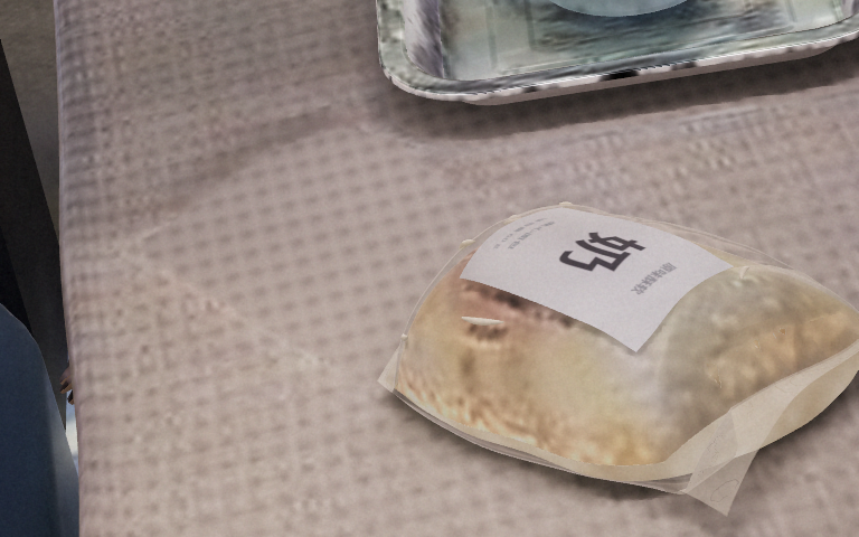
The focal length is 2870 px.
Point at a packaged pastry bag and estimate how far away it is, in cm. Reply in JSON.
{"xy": [633, 368], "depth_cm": 81.8}
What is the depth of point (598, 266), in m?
0.838
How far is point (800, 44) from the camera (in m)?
0.975
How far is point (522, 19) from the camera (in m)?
1.050
